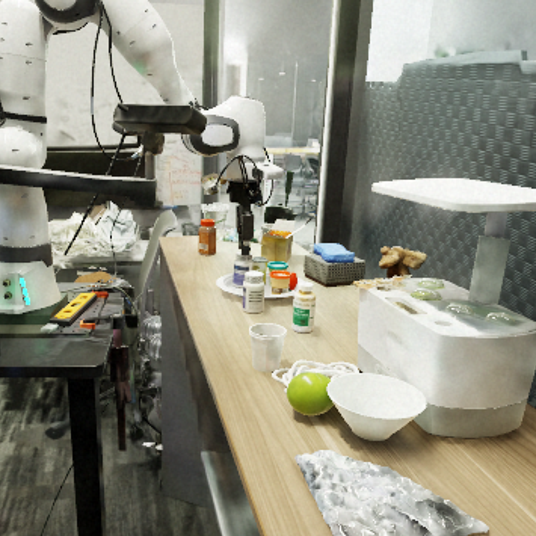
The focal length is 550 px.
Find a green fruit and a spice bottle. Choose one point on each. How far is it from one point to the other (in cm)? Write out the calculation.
Green fruit: at (302, 385), depth ≈ 73.0 cm
Spice bottle: at (207, 242), depth ≈ 162.3 cm
Gap in the image plane ≈ 29.4 cm
Depth gap = 162.3 - 73.0 = 89.3 cm
Total distance = sqrt(gap in the image plane^2 + depth gap^2) = sqrt(29.4^2 + 89.3^2) = 94.0 cm
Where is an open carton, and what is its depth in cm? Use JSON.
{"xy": [275, 252], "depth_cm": 153.6}
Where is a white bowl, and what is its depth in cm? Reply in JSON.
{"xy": [373, 406], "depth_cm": 74.9}
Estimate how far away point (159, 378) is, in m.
2.262
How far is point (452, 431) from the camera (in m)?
0.696
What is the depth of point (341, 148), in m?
1.577
